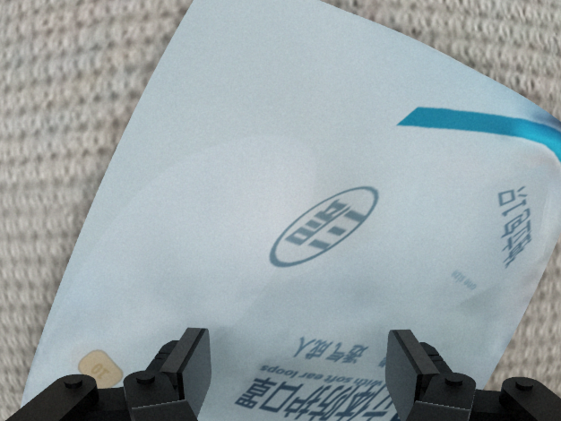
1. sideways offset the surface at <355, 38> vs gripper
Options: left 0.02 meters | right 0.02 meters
right 0.02 meters
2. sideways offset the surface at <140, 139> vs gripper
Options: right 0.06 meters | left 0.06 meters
left 0.06 meters
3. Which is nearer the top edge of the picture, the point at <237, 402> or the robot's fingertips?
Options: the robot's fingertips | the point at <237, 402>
the robot's fingertips
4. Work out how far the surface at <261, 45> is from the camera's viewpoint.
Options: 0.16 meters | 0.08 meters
0.16 meters
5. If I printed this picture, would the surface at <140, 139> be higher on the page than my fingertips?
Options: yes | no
yes
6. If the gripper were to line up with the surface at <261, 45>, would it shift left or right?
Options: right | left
left
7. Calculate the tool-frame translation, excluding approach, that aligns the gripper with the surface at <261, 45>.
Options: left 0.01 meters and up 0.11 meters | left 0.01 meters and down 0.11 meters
left 0.01 meters and up 0.11 meters
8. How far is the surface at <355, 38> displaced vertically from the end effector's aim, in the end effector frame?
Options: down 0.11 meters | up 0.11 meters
up 0.11 meters
